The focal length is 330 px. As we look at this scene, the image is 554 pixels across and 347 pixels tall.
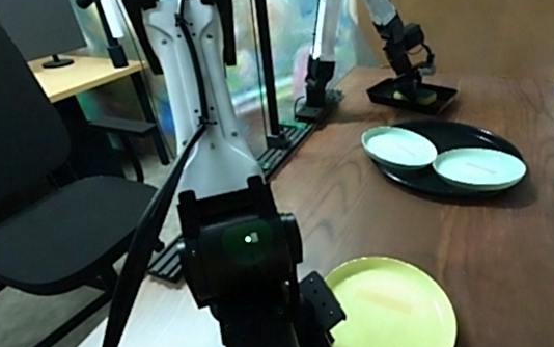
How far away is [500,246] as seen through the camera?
0.54m

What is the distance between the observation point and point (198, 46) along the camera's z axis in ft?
0.93

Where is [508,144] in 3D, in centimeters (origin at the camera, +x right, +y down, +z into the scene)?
(59.6, -7.1, 76.4)

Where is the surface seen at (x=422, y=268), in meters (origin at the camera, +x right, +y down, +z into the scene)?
(0.251, 0.159, 0.523)

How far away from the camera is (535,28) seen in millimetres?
1083

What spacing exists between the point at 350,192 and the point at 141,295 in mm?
437

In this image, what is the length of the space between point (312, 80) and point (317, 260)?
2.101ft

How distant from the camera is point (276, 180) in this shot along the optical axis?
79.6 cm

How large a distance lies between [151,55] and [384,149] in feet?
2.00

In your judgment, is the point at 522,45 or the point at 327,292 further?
the point at 522,45

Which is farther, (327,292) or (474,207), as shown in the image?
(474,207)

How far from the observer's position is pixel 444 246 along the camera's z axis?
0.55m

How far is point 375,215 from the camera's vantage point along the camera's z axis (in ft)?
2.12

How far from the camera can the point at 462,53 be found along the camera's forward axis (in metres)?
1.26

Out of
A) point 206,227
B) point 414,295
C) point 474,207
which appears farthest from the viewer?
point 474,207

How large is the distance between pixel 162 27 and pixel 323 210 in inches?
18.93

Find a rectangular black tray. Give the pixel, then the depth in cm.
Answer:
(387, 95), 113.9 cm

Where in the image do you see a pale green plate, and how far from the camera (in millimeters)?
[409,144], 835 millimeters

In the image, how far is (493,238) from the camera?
0.55 m
